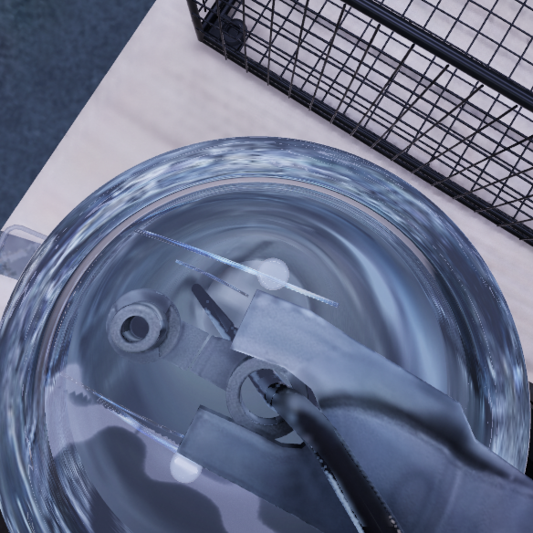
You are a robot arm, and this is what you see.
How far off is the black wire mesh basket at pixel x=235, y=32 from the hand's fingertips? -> 20.6 cm
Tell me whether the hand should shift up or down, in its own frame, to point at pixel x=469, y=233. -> down
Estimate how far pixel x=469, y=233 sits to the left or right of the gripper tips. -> 11.8 cm right
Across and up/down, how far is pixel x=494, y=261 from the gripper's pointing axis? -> 13.0 cm right and 4.7 cm down
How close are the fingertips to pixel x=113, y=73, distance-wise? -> 20.9 cm
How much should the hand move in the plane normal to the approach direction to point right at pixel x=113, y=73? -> 7.1 cm left and 4.0 cm up
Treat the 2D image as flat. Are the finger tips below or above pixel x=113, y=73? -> below
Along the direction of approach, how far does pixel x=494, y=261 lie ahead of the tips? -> 13.7 cm
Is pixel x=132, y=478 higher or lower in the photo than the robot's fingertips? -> lower
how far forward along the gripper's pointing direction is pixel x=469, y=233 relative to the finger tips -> 14.5 cm
